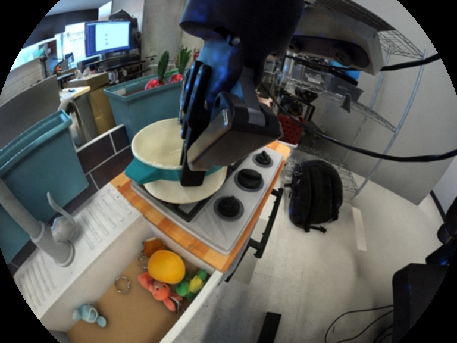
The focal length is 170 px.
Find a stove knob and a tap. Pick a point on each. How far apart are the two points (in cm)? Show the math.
Stove knob: at (225, 208), depth ≈ 24.8 cm
Tap: at (59, 210), depth ≈ 13.4 cm
Offset in the image plane ≈ 22.1 cm
Depth offset = 24.8 − 13.4 = 11.4 cm
Distance = √(offset in the image plane² + depth offset²) = √(22.1² + 11.4²) = 24.9 cm
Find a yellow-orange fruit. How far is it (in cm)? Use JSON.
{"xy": [166, 271], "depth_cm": 20.9}
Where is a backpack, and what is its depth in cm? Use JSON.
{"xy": [315, 207], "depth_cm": 87.7}
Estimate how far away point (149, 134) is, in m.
0.211
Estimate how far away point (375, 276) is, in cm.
63.9
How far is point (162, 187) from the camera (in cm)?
16.3
